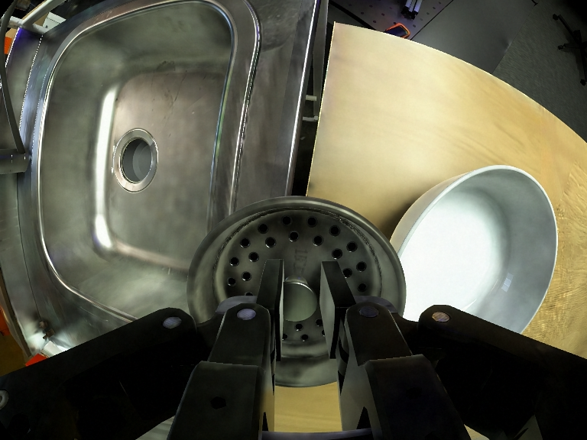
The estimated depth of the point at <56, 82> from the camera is 21.8 cm.
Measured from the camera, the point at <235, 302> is 7.0 cm away.
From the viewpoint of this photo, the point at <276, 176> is 21.1 cm away.
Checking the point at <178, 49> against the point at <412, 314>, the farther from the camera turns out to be the point at <178, 49>.
